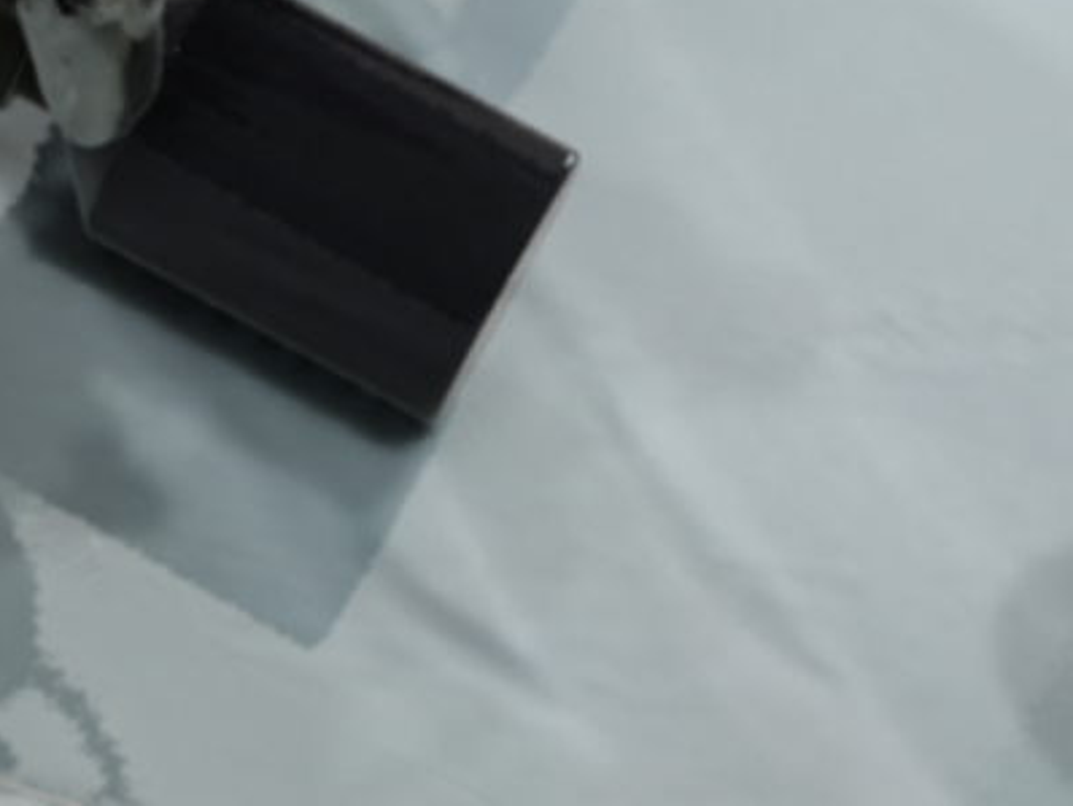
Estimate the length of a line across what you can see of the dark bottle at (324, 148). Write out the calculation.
Physical size ≈ 4.2 cm
Edge pixels: (233, 315), (382, 44)
Apparent size = √((382 - 233)² + (315 - 44)²) = 309 px
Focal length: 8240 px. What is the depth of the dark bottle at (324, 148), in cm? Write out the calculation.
Depth = focal length × physical size / apparent size = 8240 × 4.2 / 309 = 112.0 cm
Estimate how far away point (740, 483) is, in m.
1.139
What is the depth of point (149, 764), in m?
1.031
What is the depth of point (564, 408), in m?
1.137
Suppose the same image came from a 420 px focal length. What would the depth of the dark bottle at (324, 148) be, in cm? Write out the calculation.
Depth = focal length × physical size / apparent size = 420 × 4.2 / 309 = 5.7 cm
